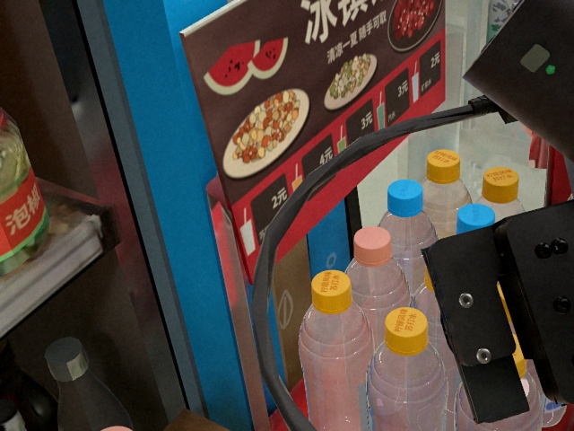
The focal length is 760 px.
For this image, determine the depth of the spot at (479, 327). (Unit: inches)
Answer: Along the camera's viewing axis, the spot at (479, 327) is 10.7in out.
How far does the spot at (355, 4) lie from the point of view of this shot? (Unit: inches)
Answer: In camera coordinates, the spot at (355, 4) has a depth of 23.0in.
How far do you reckon the spot at (240, 23) is from the spot at (479, 327)? (Unit: inches)
Answer: In the real scene, the spot at (240, 23) and the spot at (479, 327) are separated by 11.1in, point to point.
Say the depth of the spot at (247, 152). (Unit: inches)
Answer: Along the camera's viewing axis, the spot at (247, 152) is 20.5in out.
Please tell me the depth of the spot at (240, 23) as seen from the camera. (Unit: inches)
Answer: The spot at (240, 23) is at a depth of 18.9in.
Distance of the spot at (253, 116) relative to the spot at (247, 152)? (Unit: inches)
Answer: The straight-line distance between the spot at (247, 152) and the spot at (253, 116) is 1.0in.
How far into the scene is the spot at (253, 116), counting from the camera? (Unit: inches)
Answer: Along the camera's viewing axis, the spot at (253, 116) is 20.3in out.
which one closer to camera, the spot at (21, 253) or the spot at (467, 117)?
Answer: Comparing the spot at (21, 253) with the spot at (467, 117), the nearer to the camera is the spot at (467, 117).
